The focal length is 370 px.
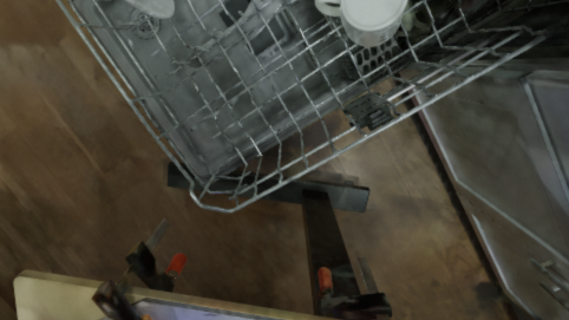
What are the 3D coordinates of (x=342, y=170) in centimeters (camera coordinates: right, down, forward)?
(19.5, 4.2, 128.1)

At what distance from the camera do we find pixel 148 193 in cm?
130.4

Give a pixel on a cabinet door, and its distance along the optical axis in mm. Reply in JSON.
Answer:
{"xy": [517, 185], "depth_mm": 728}

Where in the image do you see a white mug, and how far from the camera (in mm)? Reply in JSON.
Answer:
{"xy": [378, 6], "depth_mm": 503}

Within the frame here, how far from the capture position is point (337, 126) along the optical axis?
49.00 inches

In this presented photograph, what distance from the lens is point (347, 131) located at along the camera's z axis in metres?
0.511

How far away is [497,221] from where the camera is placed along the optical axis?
927 mm

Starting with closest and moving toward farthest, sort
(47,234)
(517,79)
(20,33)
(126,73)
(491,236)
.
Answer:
(517,79) < (126,73) < (491,236) < (20,33) < (47,234)

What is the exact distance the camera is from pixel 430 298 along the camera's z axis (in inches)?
55.28

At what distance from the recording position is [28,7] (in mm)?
1152

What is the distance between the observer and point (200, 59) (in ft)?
2.063

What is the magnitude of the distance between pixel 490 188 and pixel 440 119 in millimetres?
203

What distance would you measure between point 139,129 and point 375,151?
802 millimetres

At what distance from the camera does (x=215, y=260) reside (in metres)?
1.372

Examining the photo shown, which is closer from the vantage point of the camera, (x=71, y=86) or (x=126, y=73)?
(x=126, y=73)

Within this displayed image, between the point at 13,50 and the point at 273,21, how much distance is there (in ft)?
2.900

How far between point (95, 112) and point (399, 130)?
3.346 feet

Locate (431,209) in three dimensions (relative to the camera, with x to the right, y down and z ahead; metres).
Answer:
(0.503, 0.178, 1.315)

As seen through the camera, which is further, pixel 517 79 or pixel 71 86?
pixel 71 86
